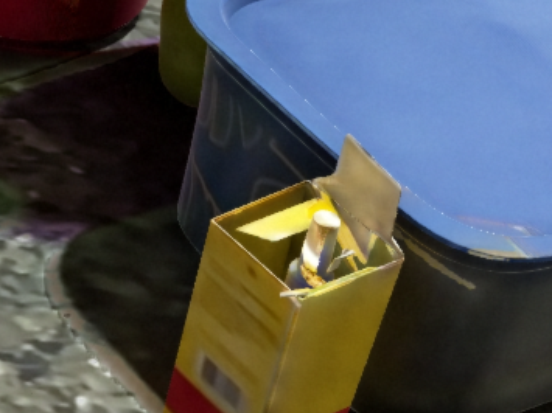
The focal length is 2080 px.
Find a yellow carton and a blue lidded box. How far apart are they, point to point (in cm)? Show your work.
Yellow carton: at (257, 350), depth ≈ 55.4 cm
Blue lidded box: at (499, 137), depth ≈ 61.4 cm
Gap across the image ≈ 9.6 cm
Depth gap = 61.4 - 55.4 = 6.0 cm
Total distance = sqrt(gap across the image^2 + depth gap^2) = sqrt(9.6^2 + 6.0^2) = 11.3 cm
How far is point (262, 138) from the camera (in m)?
0.611
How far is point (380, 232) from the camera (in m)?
0.560
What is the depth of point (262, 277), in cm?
54.0
